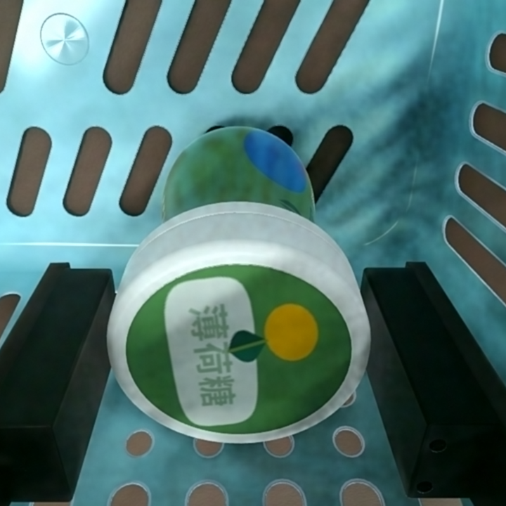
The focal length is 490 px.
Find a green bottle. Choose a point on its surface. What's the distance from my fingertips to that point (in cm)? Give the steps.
Where the fingertips would meet: at (237, 280), depth ≈ 12.7 cm
Green bottle: at (248, 350), depth ≈ 9.9 cm
Ahead = object depth - fingertip depth = 9.9 - 12.7 = -2.8 cm
Right of the fingertips ≈ 0.2 cm
Down from the fingertips ≈ 1.3 cm
Straight-line distance = √(ahead² + right² + down²) = √((-2.8)² + 0.2² + 1.3²) = 3.1 cm
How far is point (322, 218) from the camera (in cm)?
19.4
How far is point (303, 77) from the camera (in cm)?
17.0
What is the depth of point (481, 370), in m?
0.09
